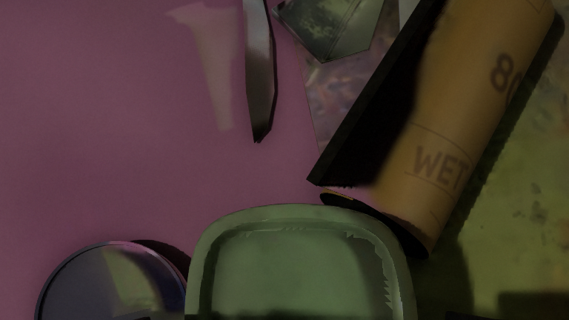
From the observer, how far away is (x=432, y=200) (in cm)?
26.8

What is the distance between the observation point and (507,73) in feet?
0.933

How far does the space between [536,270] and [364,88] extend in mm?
127

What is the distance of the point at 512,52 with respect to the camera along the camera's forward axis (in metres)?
0.284

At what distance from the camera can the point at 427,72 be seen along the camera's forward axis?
0.279 meters

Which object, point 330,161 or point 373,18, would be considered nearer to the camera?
point 330,161

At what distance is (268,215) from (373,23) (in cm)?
15.5

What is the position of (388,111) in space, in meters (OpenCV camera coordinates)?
(0.046, -0.021, 0.280)

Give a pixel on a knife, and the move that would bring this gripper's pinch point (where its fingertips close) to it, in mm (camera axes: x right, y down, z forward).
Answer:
(264, 71), offset (-15, -103, 101)

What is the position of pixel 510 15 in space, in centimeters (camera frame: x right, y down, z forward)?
(10.1, -6.5, 28.4)

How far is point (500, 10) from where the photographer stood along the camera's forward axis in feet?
0.930

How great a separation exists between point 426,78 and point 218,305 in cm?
13.2

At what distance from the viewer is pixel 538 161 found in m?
0.327

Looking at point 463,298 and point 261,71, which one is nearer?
point 463,298

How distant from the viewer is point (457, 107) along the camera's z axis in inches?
10.75

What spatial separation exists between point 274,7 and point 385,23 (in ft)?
0.200

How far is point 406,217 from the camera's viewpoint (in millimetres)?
263

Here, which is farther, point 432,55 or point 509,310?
point 509,310
